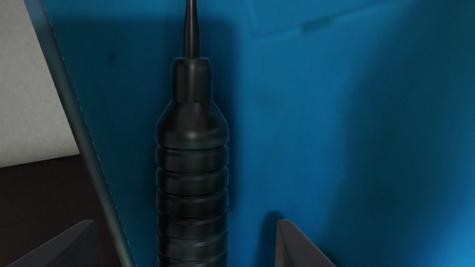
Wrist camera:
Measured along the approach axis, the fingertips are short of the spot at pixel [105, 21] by 2.4 centimetres.
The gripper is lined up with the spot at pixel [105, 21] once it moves 1.8 centimetres left and 4.1 centimetres up.
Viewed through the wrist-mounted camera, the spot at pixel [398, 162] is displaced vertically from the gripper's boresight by 1.1 centimetres up.
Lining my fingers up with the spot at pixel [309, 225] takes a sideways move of 2.7 centimetres right.
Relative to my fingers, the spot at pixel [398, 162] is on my right.
